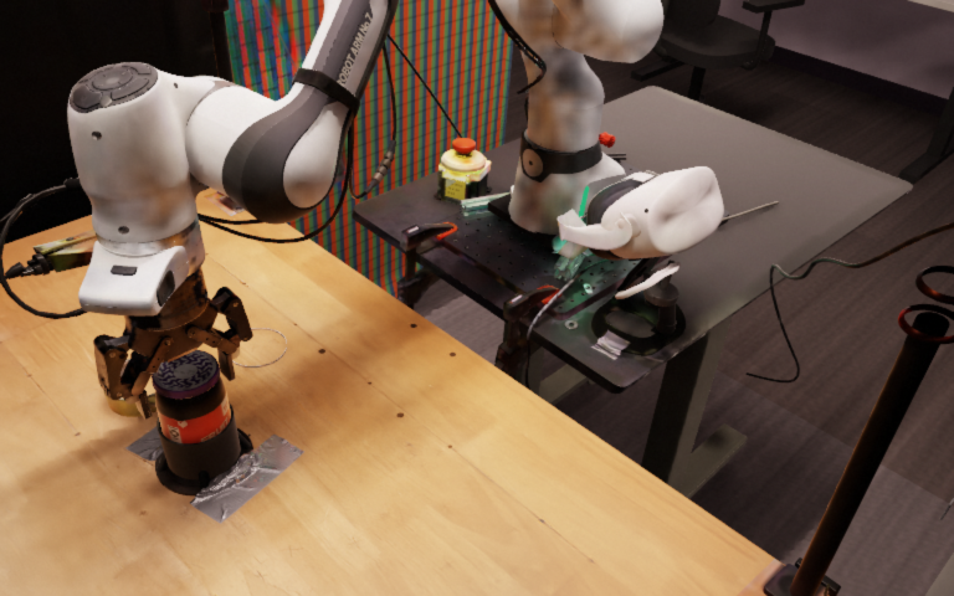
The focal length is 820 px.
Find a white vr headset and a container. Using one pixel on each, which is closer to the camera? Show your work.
White vr headset: pixel (668, 227), depth ≈ 104.6 cm
Container: pixel (189, 422), depth ≈ 83.8 cm
Comparison: 83.8 < 104.6
Answer: container
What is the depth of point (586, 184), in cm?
124.4
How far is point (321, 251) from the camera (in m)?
1.269
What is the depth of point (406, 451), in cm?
94.8
